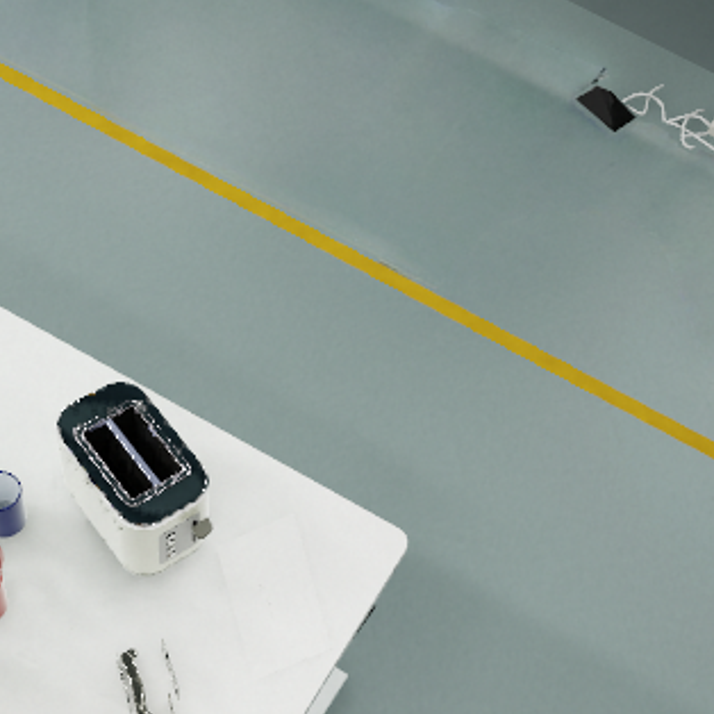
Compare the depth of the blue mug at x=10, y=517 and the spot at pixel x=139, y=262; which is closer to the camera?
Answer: The blue mug at x=10, y=517 is in front.
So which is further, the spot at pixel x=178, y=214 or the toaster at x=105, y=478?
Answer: My answer is the spot at pixel x=178, y=214.
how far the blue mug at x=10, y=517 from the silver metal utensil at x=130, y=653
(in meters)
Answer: The distance is about 0.28 m.
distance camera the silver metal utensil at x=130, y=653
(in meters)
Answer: Close to 1.88 m.
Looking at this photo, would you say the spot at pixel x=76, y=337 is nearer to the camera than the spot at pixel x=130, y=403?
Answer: No.
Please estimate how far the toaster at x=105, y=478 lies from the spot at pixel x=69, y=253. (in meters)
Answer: Best guess: 1.59 m.
